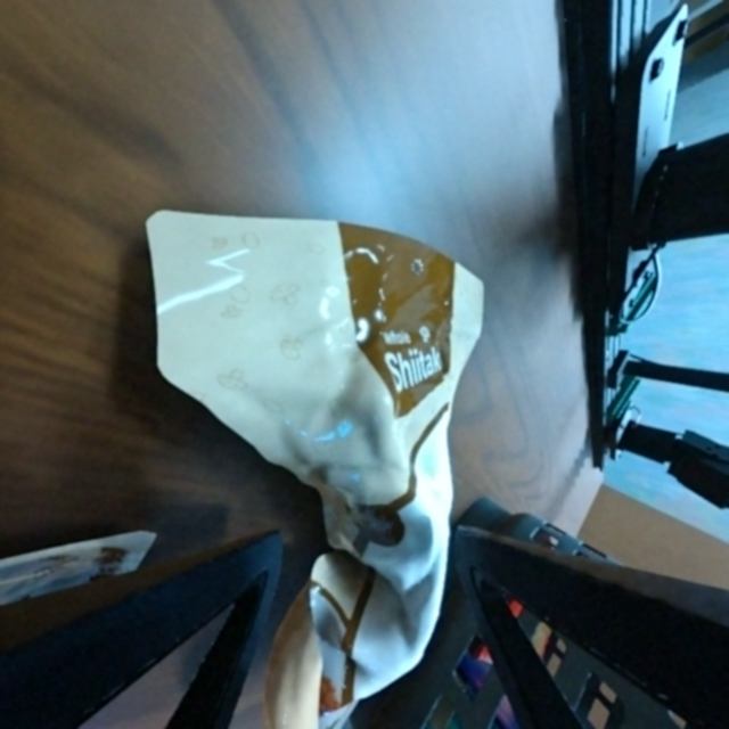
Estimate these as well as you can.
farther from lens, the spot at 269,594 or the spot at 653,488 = spot at 653,488
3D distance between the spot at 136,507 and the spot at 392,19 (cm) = 19
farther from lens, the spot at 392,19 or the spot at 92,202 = spot at 392,19
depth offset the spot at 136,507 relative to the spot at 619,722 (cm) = -20
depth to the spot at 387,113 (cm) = 8
